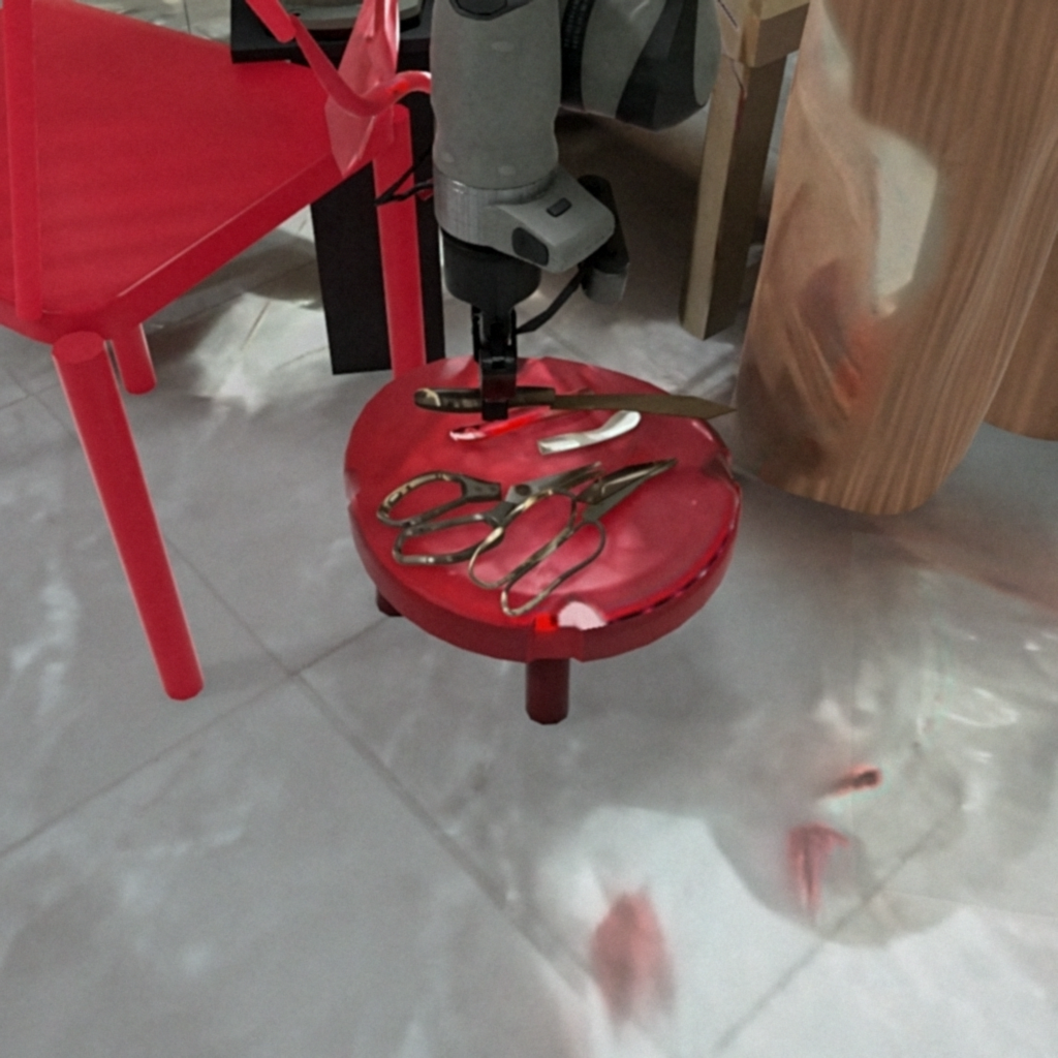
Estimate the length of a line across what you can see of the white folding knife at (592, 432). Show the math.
Physical size ≈ 9.9 cm
Opposite edges: (540, 451), (639, 416)
Size in pixels = √((639 − 540)² + (451 − 416)²) = 105 px
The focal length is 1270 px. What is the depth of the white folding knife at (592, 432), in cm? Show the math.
Distance = focal length × physical size ÷ size in pixels = 1270 × 9.9 ÷ 105 = 119.7 cm
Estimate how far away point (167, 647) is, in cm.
107.2
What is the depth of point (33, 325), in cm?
88.3
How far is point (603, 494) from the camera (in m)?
1.062
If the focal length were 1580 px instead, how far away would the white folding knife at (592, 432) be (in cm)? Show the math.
Distance = focal length × physical size ÷ size in pixels = 1580 × 9.9 ÷ 105 = 149.0 cm
